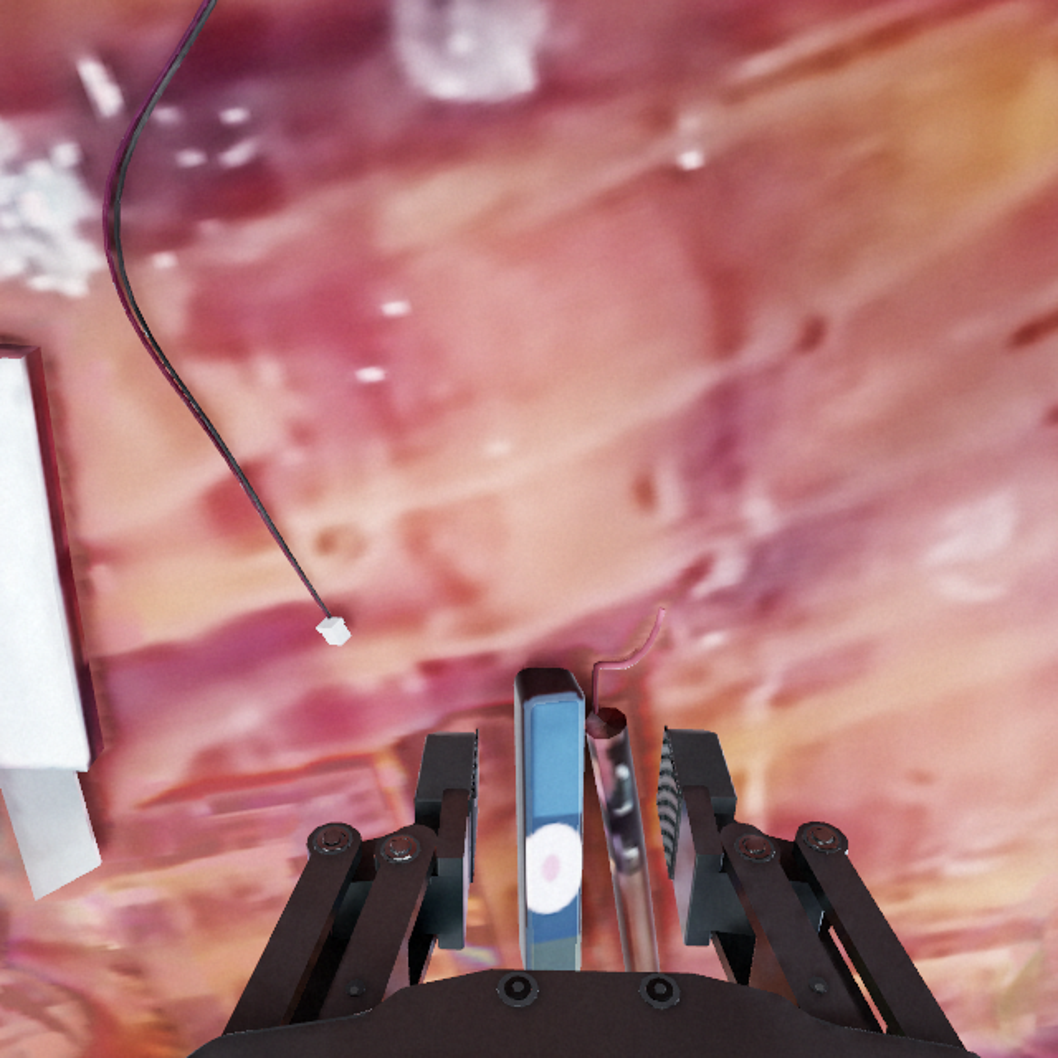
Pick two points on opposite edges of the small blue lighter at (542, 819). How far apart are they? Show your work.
Actual size ≈ 1.3 cm
Edges: (517, 819), (583, 819)
Size in pixels = 583 − 517 = 66 px
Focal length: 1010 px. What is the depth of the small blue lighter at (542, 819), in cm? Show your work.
Distance = focal length × actual size ÷ size in pixels = 1010 × 1.3 ÷ 66 = 19.9 cm
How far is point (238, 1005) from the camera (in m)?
0.12
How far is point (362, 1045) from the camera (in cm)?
11.1
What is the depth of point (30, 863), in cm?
21.4
